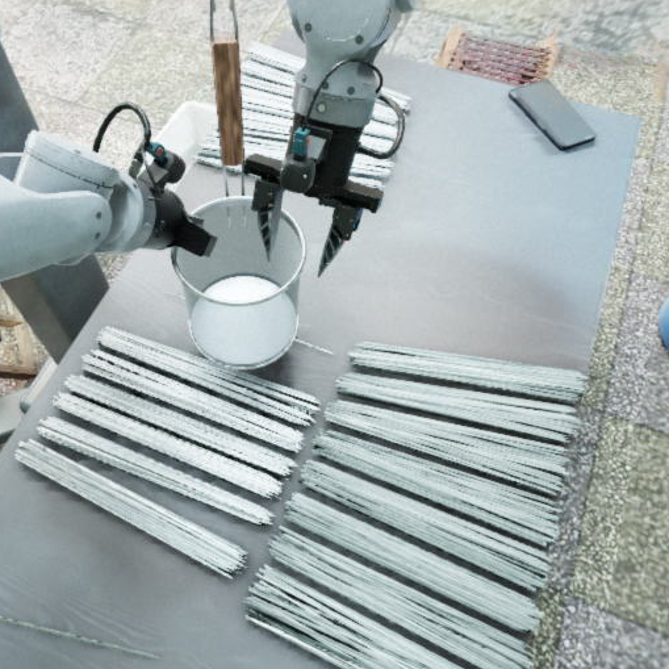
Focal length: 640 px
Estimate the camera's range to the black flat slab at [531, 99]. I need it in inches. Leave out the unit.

46.9

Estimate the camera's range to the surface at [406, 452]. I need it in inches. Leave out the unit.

33.7

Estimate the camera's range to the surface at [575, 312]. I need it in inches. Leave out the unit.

38.6

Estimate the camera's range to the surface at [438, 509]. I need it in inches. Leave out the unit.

32.3

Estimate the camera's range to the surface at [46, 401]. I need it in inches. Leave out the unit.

33.8

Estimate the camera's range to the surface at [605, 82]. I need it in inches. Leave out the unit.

78.1

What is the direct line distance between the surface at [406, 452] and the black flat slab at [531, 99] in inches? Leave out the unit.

28.4

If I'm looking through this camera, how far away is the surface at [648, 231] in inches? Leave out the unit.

67.1

